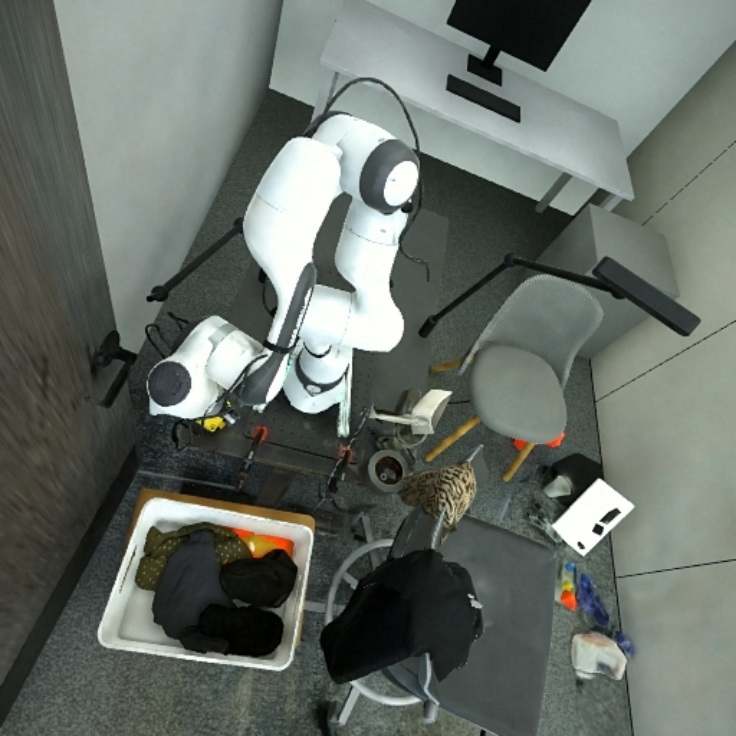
deeper of the dark grey cloth at pixel 199,585 and the black garment at pixel 374,623	The dark grey cloth
the spot at pixel 454,720/the chair at pixel 536,371 farther from lens	The chair at pixel 536,371
camera depth of the spot at pixel 298,502	2.01 m
the spot at pixel 28,121 z-depth	0.57 m
